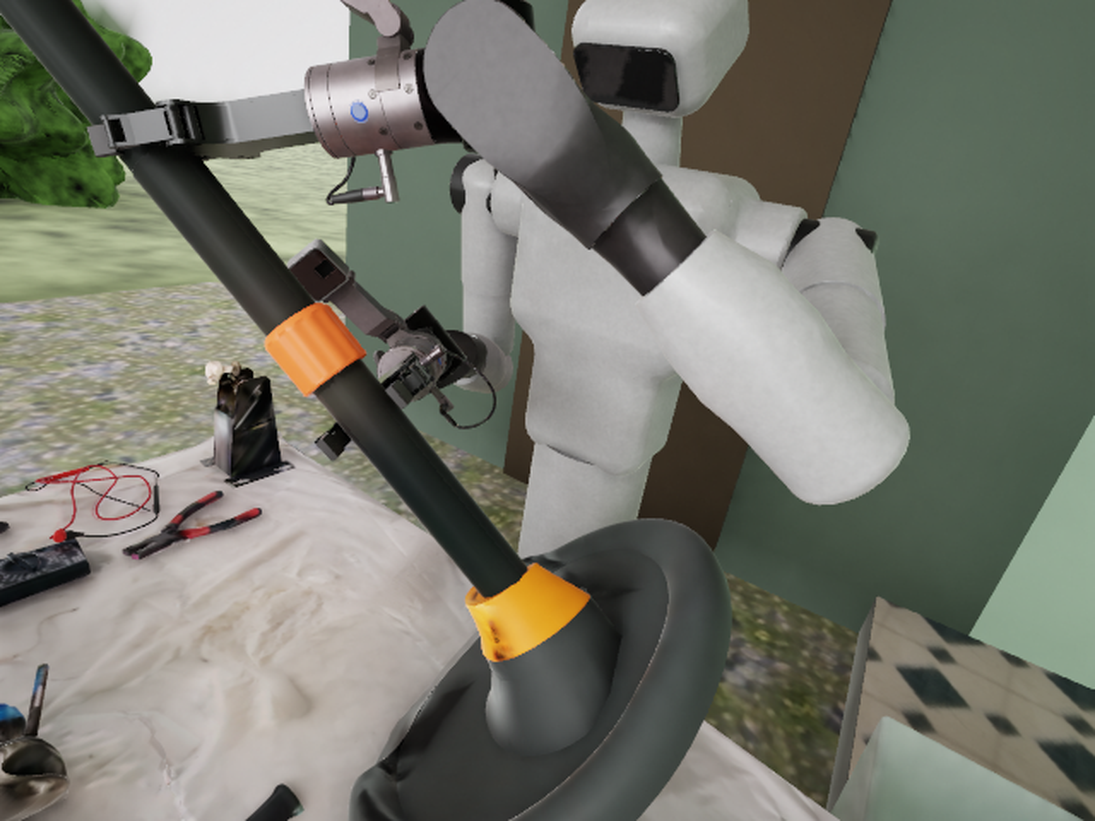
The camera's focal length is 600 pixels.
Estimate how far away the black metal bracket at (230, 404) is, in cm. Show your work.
Physical size ≈ 21.4 cm
Endpoints: (217, 361), (253, 482)
Size in the image = sqrt((253 - 217)^2 + (482 - 361)^2) = 126 px
Depth = focal length * physical size / size in the image = 600 * 21.4 / 126 = 101.9 cm
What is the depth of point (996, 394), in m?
1.56
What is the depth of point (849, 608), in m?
1.92
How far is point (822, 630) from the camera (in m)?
1.92
